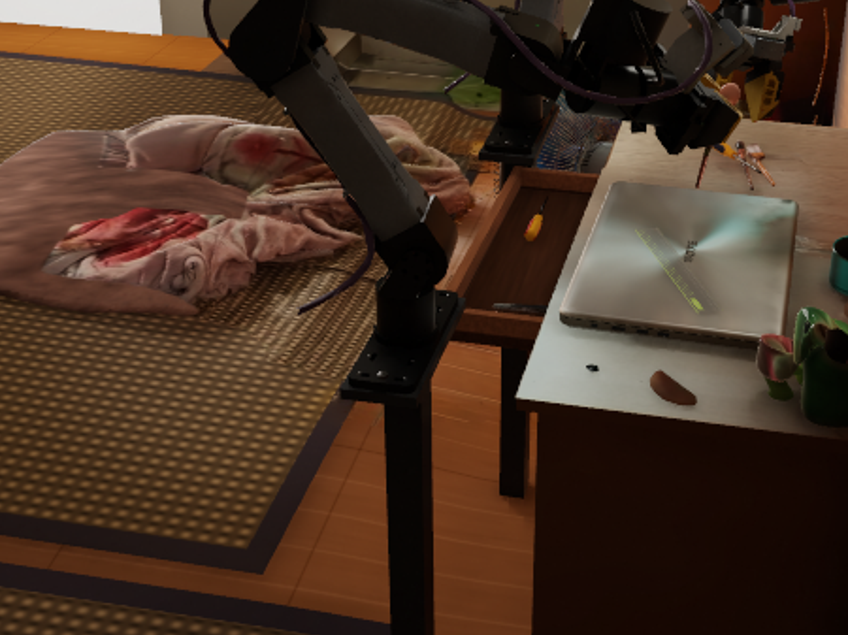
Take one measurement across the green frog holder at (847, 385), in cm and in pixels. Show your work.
Physical span: about 8.6 cm
Edges: (801, 396), (846, 324)
Apparent span = sqrt((846 - 801)^2 + (396 - 324)^2) = 85 px
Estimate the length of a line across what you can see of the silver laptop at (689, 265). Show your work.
Physical span: about 24.3 cm
Edges: (582, 254), (791, 277)
Apparent span = sqrt((791 - 582)^2 + (277 - 254)^2) = 210 px
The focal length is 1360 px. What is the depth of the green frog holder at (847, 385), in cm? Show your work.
Depth = focal length * physical span / apparent span = 1360 * 8.6 / 85 = 137.6 cm
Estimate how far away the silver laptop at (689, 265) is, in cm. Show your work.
Depth = focal length * physical span / apparent span = 1360 * 24.3 / 210 = 157.4 cm
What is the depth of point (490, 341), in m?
1.582
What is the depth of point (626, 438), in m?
1.386
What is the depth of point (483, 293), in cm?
167.5
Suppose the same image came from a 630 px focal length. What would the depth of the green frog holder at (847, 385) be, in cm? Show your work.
Depth = focal length * physical span / apparent span = 630 * 8.6 / 85 = 63.7 cm
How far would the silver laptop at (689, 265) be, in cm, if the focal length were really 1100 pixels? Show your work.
Depth = focal length * physical span / apparent span = 1100 * 24.3 / 210 = 127.3 cm
